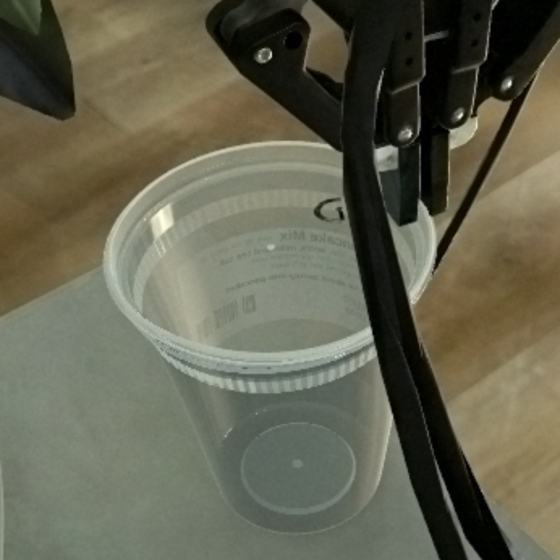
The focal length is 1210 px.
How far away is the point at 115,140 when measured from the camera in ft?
5.844

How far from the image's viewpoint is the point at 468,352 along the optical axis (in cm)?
142.1

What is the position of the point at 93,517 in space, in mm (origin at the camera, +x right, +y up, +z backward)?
(-84, -107, -544)

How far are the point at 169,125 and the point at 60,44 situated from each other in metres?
1.394

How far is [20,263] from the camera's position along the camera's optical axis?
1.600 m

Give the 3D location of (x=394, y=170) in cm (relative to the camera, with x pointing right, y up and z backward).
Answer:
(3.9, 3.7, -41.0)

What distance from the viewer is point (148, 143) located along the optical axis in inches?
69.64

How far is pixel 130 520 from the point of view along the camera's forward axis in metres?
0.541

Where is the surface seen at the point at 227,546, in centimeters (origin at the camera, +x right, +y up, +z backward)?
(-2.3, -11.6, -52.7)

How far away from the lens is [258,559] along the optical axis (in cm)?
52.1

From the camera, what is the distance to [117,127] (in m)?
1.805

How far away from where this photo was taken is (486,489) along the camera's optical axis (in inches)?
50.34

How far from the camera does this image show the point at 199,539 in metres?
0.531
